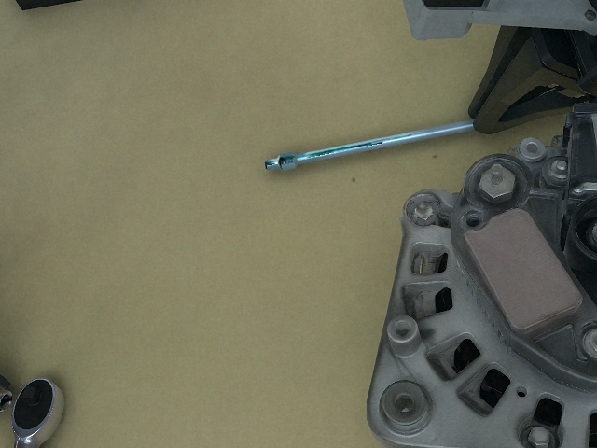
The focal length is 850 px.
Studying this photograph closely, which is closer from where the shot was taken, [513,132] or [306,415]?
[306,415]

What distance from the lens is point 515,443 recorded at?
0.288 metres

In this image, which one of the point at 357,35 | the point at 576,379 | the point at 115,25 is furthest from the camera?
the point at 115,25

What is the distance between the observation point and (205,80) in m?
0.566

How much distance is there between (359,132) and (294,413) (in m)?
0.180

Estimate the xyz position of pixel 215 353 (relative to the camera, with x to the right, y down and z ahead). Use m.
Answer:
(-0.046, 0.071, 0.467)

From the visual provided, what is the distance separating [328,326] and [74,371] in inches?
5.77

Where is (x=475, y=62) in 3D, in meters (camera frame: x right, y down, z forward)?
(0.111, -0.102, 0.533)

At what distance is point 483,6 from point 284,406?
22.5 cm

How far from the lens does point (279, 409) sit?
44.4cm

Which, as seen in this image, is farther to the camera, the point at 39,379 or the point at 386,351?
the point at 39,379

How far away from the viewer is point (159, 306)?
487 millimetres

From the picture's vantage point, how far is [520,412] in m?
0.293

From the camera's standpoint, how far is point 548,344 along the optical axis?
0.935 feet

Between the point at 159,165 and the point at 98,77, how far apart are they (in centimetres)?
9.4

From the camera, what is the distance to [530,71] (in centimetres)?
43.1

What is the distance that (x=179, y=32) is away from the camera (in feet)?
1.944
